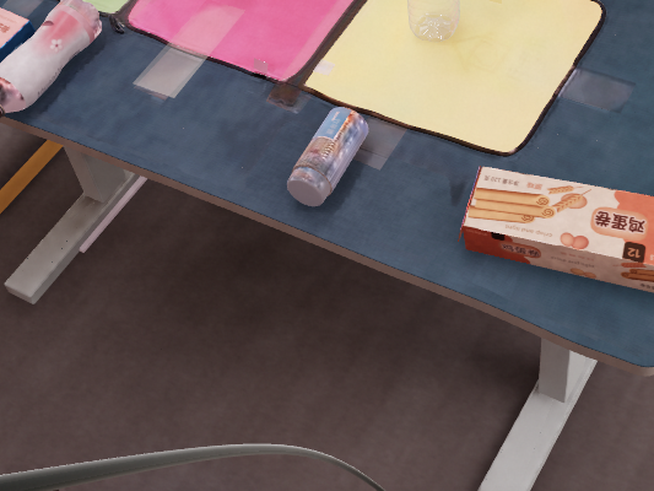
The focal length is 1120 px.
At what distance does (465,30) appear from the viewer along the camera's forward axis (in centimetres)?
144.4

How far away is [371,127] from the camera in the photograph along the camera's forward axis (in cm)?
136.6

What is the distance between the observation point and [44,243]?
2.228 metres

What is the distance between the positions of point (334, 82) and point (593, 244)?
419 millimetres

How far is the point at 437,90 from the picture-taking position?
1386 millimetres

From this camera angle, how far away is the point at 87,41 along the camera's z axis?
1484 millimetres

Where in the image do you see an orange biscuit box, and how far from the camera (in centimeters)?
[647,226], 116.8 centimeters

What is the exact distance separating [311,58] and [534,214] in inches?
15.94

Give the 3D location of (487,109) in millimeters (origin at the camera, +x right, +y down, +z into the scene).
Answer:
(194, -164, 1356)

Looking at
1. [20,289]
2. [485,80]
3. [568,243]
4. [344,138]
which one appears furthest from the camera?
[20,289]

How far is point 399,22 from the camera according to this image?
1467 millimetres

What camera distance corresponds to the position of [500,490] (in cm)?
180.6

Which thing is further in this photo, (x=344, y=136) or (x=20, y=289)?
(x=20, y=289)

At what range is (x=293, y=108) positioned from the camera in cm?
140.0

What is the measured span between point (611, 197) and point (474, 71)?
0.937ft

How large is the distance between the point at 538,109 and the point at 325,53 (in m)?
0.287

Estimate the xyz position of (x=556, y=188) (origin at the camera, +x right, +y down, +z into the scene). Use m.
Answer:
(0.247, -0.062, 1.213)
